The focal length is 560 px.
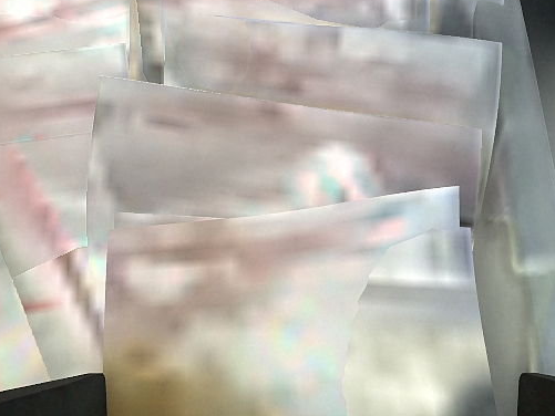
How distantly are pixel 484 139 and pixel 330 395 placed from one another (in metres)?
0.06

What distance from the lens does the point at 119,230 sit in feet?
0.36

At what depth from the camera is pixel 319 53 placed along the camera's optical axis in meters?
0.13

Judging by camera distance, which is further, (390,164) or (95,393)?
(390,164)

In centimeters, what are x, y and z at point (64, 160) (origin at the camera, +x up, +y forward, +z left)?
(1.1, 13.2, 5.0)

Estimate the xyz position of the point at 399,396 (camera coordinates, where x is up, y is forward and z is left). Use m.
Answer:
(-0.034, 0.102, -0.022)

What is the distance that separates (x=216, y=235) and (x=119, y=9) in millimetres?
73

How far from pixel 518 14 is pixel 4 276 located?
132mm

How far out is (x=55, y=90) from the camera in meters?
0.14

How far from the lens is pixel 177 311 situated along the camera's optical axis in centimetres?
10.7

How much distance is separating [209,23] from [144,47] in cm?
1.8

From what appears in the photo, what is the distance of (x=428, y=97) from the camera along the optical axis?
0.12m

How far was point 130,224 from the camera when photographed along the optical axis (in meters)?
0.12

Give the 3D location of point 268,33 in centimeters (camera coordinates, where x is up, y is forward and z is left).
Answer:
(4.3, 13.5, 0.2)

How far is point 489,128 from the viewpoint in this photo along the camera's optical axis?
12.2cm

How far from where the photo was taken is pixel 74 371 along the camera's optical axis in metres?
0.12

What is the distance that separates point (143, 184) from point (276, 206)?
0.03 metres

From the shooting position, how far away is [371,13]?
0.14 m

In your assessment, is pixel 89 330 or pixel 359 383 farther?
pixel 89 330

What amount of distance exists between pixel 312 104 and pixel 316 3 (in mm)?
25
